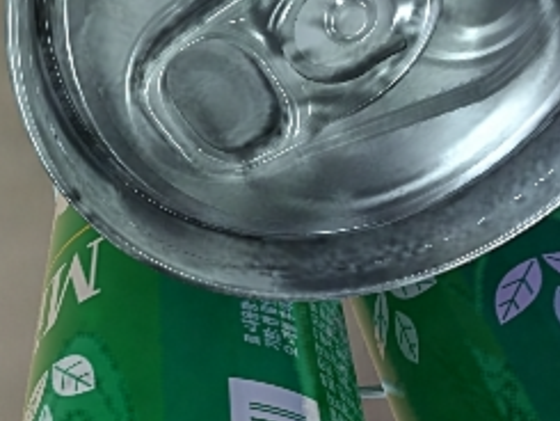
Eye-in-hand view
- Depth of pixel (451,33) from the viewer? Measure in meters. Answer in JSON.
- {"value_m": 0.073}
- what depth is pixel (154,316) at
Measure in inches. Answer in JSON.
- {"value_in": 4.6}
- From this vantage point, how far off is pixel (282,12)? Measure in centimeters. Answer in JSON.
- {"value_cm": 6.7}
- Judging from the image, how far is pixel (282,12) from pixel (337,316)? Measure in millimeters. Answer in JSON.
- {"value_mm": 78}
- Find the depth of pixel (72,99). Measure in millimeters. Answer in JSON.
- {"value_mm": 71}
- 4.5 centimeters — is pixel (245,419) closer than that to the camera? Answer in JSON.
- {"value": false}
